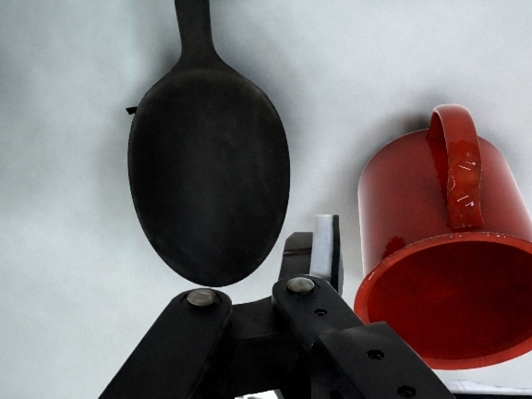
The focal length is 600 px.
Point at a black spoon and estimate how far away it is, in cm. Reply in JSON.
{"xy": [212, 186], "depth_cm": 29.9}
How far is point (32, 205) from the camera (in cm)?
32.6
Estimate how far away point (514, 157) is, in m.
0.302
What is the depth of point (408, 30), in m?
0.257
